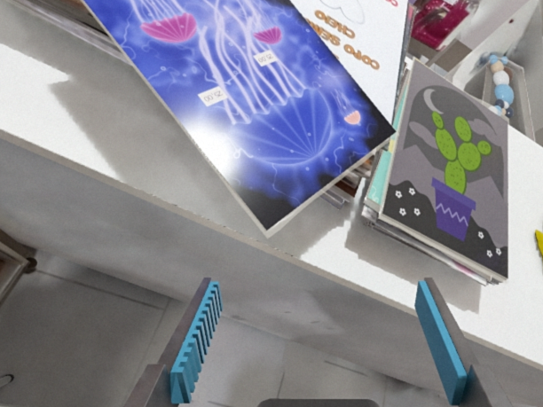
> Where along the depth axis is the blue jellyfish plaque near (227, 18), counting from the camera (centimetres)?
Estimated at 35.2 cm.
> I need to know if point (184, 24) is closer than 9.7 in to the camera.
no
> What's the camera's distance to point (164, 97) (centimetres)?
Depth: 29.9 cm.
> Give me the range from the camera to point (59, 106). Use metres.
It's 0.386 m away.
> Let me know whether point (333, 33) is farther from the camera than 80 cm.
no
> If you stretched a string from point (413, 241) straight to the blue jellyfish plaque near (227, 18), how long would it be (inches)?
Roughly 13.0 in.
